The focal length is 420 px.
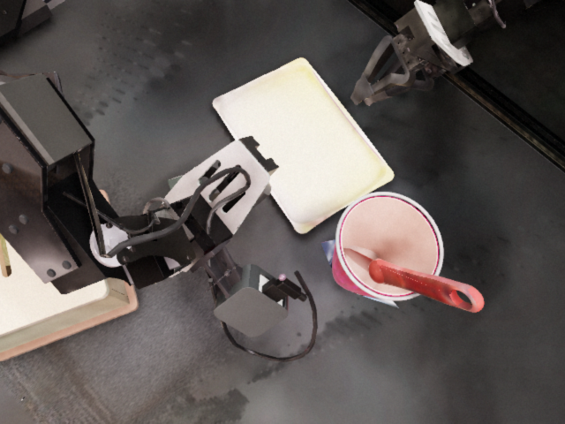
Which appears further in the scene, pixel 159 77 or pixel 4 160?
pixel 159 77

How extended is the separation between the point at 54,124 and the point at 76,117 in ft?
0.060

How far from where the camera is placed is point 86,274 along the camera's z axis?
0.770ft

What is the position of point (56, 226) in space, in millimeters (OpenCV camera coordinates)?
(-121, 8, 218)

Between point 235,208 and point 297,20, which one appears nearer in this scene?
point 235,208

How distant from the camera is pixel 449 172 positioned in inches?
20.57

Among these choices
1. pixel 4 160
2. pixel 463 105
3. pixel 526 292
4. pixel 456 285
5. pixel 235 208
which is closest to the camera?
pixel 4 160

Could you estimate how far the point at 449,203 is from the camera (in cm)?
50.9

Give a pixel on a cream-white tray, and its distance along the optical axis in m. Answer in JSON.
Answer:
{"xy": [320, 148], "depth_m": 0.518}

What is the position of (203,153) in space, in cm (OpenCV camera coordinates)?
(-9.7, -7.2, 50.9)

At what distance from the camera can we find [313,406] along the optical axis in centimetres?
42.6

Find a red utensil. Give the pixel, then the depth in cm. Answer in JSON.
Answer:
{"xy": [392, 275], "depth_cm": 36.8}

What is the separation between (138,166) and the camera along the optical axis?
498 millimetres

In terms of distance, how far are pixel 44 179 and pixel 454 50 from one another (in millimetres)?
395

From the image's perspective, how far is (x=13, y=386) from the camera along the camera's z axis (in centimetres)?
41.2

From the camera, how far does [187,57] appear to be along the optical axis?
553 millimetres

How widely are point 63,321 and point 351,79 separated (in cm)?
44.6

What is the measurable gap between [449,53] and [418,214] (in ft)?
0.532

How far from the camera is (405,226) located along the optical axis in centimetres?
41.5
